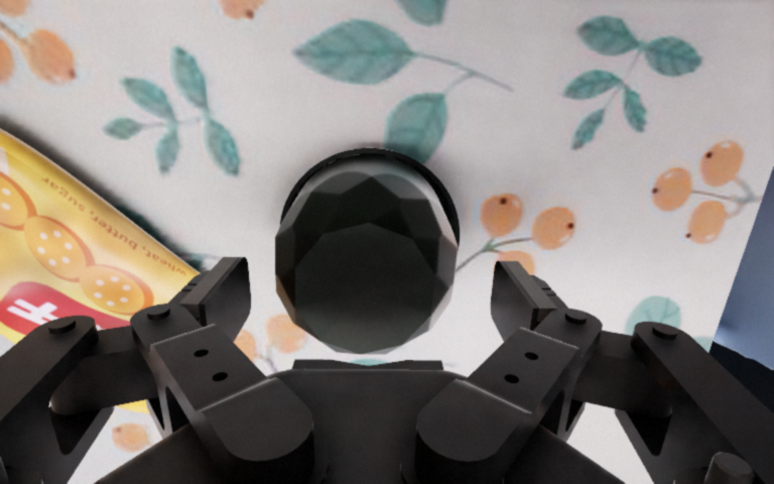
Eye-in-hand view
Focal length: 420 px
Quick check: pixel (128,292) or pixel (647,247), which is closer to the claw?
Should be pixel (128,292).
is pixel (187,160) more right than the gripper fingers
Reply YES or NO.
NO
My camera shows pixel (187,160); should I move up or down in this frame to point straight at it?
The answer is up.
How far must the jaws travel forward to reach the level of pixel (187,160), in centimeters?
6.0 cm in the pointing direction.
